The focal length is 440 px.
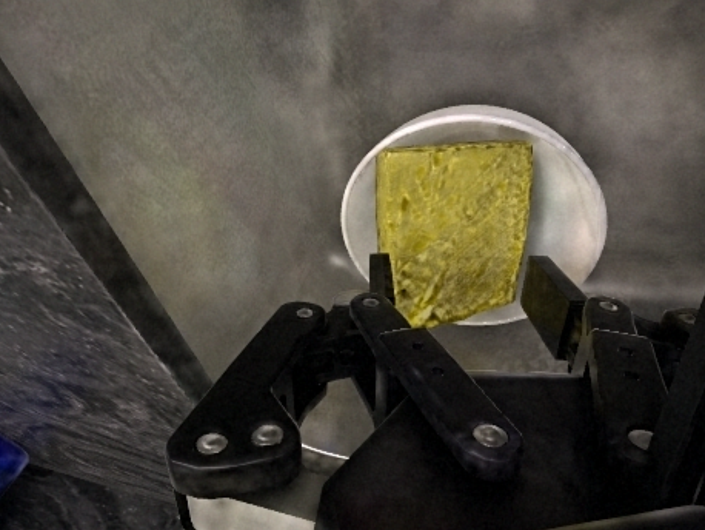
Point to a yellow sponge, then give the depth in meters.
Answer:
[479, 197], 0.202 meters

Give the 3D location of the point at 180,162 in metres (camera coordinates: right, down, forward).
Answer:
(-0.066, -0.039, 0.168)

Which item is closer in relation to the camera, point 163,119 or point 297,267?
point 163,119

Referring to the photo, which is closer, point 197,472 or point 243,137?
point 197,472

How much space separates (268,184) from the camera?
223 millimetres

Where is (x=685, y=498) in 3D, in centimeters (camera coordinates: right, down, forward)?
(5.0, 3.5, 6.6)

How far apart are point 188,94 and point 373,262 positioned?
0.313 feet

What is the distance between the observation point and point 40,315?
0.546 ft

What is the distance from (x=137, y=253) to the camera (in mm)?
153

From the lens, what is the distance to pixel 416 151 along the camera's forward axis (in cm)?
18.3

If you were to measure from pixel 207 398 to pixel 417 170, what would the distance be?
0.132 meters

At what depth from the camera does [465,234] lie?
0.677 ft

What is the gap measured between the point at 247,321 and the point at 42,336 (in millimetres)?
85

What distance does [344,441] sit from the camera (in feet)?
0.723

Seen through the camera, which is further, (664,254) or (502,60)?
(664,254)

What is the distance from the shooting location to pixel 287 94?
0.726 ft

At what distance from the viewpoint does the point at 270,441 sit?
0.078 m
